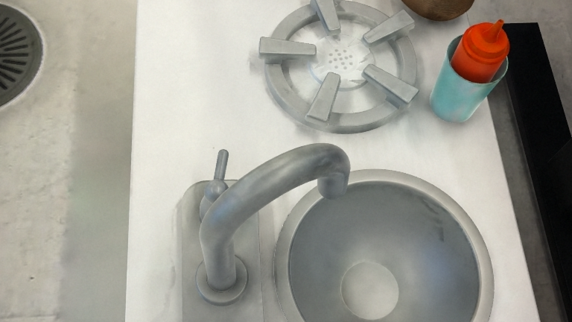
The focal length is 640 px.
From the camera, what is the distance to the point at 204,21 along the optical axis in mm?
568

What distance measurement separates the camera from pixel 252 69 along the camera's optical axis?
1.802 ft

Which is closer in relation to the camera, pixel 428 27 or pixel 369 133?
pixel 369 133

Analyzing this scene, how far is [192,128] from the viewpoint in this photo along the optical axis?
52.1 centimetres

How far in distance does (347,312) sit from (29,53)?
78.8 centimetres

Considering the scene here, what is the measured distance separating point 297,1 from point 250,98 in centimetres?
11.2

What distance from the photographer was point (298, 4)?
1.910ft

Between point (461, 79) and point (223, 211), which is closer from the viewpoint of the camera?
point (223, 211)

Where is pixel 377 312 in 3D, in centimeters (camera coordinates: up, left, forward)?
(-12.5, -7.5, 52.6)

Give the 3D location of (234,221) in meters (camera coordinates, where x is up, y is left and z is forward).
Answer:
(-0.032, 0.027, 0.333)

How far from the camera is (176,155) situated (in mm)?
510

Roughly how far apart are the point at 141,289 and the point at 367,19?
30.1cm

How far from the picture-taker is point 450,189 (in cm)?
51.0

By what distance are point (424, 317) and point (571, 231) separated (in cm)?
47.3

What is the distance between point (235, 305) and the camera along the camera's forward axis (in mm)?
446

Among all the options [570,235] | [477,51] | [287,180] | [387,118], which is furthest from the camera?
[570,235]

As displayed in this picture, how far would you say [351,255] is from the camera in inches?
21.37
